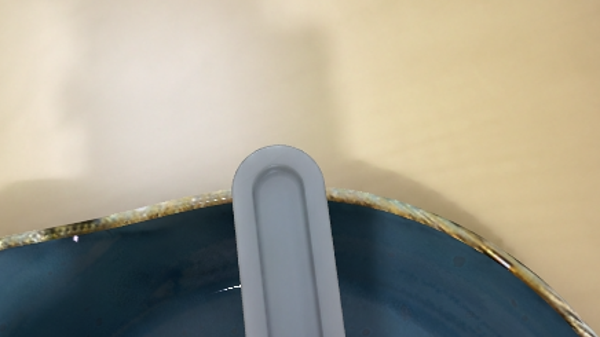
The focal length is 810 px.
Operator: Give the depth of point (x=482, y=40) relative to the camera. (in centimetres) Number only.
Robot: 27.3
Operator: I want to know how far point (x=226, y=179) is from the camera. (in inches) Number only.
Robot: 10.0
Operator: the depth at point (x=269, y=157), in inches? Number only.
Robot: 6.4
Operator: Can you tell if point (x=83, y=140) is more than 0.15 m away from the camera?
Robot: yes
